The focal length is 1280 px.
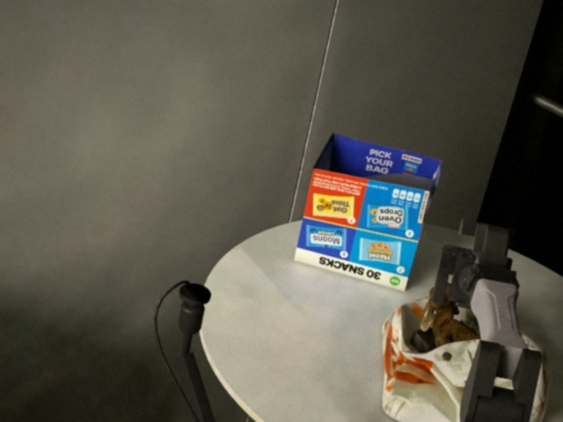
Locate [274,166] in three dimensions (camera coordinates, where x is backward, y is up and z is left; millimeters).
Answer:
(-3050, 106, 18)

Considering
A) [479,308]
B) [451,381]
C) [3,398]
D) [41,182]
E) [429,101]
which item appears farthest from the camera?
[429,101]

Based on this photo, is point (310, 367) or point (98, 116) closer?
point (310, 367)

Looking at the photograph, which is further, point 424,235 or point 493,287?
point 424,235

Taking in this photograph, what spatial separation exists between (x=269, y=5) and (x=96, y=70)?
1.575ft

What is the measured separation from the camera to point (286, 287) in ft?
8.40

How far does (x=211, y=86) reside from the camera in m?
2.73

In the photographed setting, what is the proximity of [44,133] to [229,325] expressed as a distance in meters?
0.50

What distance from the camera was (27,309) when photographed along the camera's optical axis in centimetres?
262.0

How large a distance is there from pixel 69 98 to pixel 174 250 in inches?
23.40

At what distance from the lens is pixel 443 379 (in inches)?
88.96

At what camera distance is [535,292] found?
2.72 metres

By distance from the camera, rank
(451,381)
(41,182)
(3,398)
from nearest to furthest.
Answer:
(451,381) < (41,182) < (3,398)

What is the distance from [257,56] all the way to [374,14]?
15.98 inches

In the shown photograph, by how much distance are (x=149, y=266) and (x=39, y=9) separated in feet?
2.58

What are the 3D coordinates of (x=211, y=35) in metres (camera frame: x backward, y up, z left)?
(-2.645, 0.364, 0.145)

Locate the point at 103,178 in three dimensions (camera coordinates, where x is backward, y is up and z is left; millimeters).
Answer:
(-2603, 65, 363)

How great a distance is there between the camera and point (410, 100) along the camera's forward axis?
3387mm

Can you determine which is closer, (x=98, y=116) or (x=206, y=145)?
(x=98, y=116)

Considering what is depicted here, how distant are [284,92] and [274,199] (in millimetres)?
305

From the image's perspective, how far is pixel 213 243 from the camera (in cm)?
301.3

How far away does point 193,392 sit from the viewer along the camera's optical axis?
69.40 inches

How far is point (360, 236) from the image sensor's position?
8.487 feet
